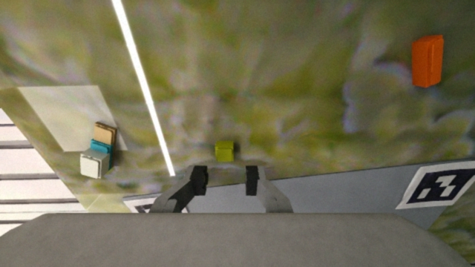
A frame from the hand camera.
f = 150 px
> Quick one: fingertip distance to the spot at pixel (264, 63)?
About 8.9 cm from the spot at pixel (264, 63).
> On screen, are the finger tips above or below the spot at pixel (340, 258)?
The finger tips appear above the spot at pixel (340, 258) in the camera image.
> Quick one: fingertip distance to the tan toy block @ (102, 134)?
About 10.9 cm from the tan toy block @ (102, 134).
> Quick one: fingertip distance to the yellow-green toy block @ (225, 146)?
About 2.0 cm from the yellow-green toy block @ (225, 146).
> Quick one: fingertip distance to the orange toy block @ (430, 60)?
About 15.8 cm from the orange toy block @ (430, 60).
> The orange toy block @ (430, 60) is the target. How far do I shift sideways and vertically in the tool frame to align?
The sideways and vertical offset from the gripper's axis to the orange toy block @ (430, 60) is 13.3 cm to the right and 8.4 cm up.
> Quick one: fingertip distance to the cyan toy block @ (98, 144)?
About 11.2 cm from the cyan toy block @ (98, 144).
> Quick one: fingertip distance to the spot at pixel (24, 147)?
About 20.3 cm from the spot at pixel (24, 147).
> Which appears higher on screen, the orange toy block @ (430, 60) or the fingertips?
In the image, the orange toy block @ (430, 60) appears higher than the fingertips.
